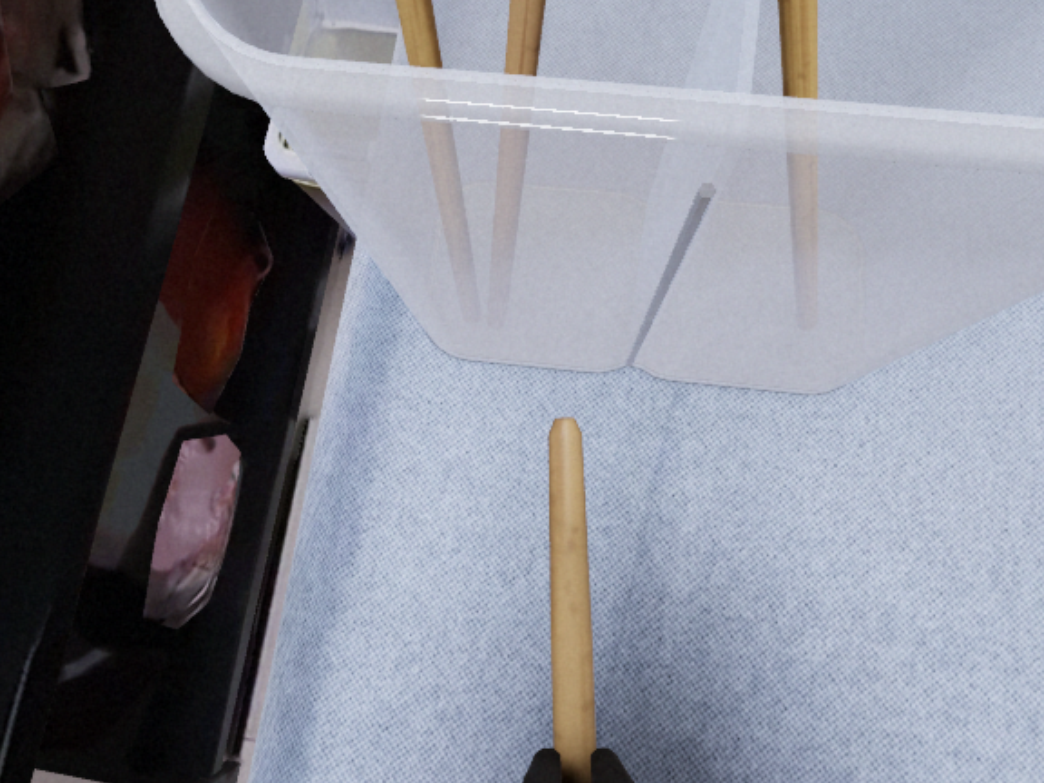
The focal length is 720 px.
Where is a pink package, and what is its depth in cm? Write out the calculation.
Location: (211, 517)
Opposite edges: (170, 626), (217, 435)
Size in pixels = sqrt((217 - 170)^2 + (626 - 435)^2) = 197 px
Actual size: about 24.5 cm
Depth = focal length * actual size / size in pixels = 720 * 24.5 / 197 = 89.5 cm
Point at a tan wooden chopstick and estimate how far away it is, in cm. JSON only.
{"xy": [522, 46], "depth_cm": 13.5}
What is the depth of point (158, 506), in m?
0.99
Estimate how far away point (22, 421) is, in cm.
60.6
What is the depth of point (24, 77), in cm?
57.4
